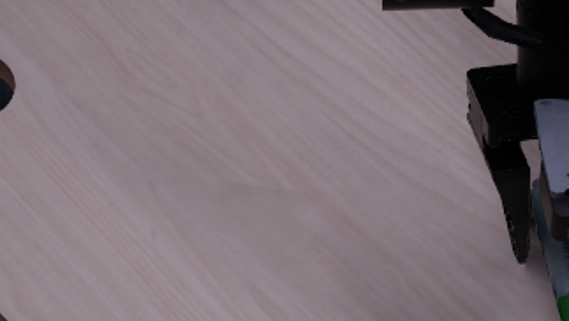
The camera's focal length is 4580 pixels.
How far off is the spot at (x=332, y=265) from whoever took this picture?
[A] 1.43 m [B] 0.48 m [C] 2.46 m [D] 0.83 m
C
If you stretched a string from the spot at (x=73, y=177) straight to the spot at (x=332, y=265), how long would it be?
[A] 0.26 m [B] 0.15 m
B
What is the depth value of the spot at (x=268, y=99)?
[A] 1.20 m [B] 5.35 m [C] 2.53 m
C
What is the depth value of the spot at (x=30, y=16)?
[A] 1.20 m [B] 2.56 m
B
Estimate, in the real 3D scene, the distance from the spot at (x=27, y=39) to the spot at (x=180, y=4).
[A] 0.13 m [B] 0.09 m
B
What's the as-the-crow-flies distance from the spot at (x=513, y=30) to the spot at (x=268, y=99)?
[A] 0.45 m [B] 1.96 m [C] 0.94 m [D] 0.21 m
D
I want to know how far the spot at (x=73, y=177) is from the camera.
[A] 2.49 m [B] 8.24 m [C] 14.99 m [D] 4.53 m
A
